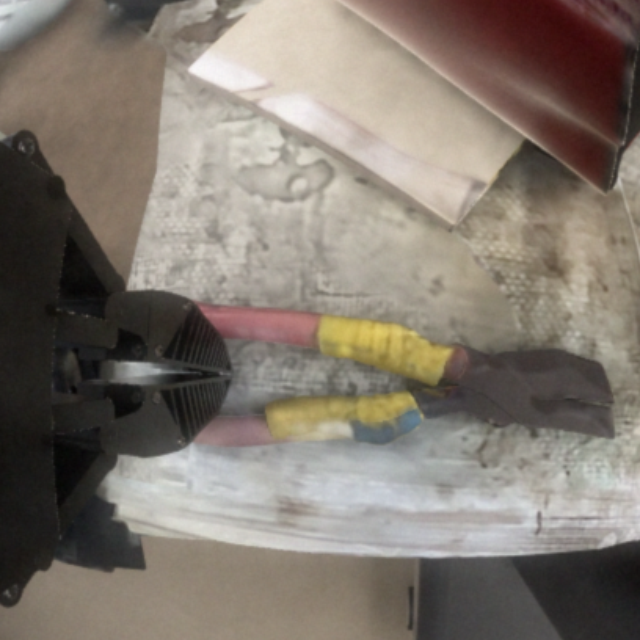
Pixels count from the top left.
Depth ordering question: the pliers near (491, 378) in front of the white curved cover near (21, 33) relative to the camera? yes
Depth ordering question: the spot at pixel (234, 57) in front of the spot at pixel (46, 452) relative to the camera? no
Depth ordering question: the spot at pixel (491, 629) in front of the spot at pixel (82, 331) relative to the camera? no
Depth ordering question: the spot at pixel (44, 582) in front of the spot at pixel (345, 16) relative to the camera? no
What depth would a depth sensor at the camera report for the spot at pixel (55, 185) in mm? around 74 mm
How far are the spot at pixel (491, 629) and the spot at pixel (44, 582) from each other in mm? around 1229 mm
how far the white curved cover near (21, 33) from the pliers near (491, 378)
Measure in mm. around 398 mm
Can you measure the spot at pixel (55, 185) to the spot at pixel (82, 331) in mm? around 39 mm
